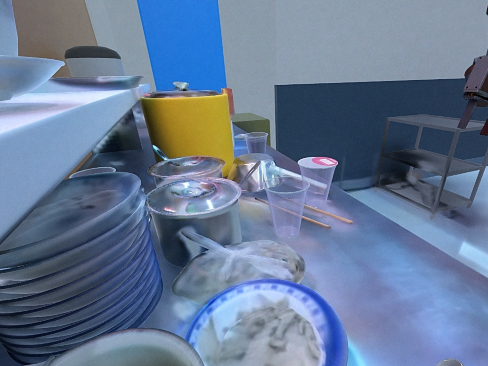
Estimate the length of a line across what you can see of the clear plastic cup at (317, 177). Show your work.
Physical span ≈ 13.3 cm
Opposite edges: (317, 156), (317, 207)
Apparent span = 207 - 156 = 51 px
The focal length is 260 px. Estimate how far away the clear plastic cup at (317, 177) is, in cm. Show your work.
Distance = focal length × physical span / apparent span = 260 × 13.3 / 51 = 67.8 cm
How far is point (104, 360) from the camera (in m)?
0.249
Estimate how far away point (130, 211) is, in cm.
27.7
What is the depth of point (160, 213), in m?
0.417
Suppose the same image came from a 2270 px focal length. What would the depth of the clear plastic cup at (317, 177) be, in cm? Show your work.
Distance = focal length × physical span / apparent span = 2270 × 13.3 / 51 = 592.0 cm
